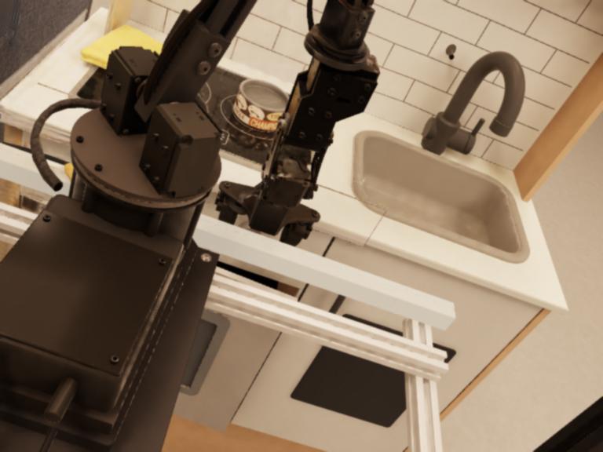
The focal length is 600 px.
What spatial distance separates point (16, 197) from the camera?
2.243ft

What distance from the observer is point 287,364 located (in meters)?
0.829

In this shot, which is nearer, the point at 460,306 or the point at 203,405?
the point at 460,306

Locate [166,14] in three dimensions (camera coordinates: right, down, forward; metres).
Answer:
(-0.182, -0.285, 0.809)

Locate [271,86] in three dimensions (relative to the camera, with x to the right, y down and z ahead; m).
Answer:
(-0.038, -0.175, 0.757)

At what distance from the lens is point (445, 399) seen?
84.5 centimetres

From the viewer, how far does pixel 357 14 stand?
417mm

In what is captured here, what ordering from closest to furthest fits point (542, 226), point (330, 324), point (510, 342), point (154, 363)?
point (154, 363)
point (330, 324)
point (510, 342)
point (542, 226)

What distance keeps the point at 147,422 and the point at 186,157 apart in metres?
0.165

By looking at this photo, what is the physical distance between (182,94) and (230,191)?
0.206 meters

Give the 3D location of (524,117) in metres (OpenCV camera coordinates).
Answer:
(0.317, -0.154, 0.855)

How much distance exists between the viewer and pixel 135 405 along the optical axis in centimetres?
37.6

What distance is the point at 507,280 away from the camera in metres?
0.699

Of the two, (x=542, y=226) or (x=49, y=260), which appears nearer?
(x=49, y=260)

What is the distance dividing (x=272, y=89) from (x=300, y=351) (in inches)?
13.65

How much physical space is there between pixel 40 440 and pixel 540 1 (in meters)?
0.730

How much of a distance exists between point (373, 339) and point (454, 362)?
341 mm

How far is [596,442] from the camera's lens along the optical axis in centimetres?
29.2

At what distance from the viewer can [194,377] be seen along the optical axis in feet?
2.735

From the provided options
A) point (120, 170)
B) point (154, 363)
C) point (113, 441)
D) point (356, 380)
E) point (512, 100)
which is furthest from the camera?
point (356, 380)

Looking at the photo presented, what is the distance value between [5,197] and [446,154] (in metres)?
0.581

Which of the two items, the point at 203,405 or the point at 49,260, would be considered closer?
the point at 49,260

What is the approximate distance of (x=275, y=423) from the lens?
3.028ft
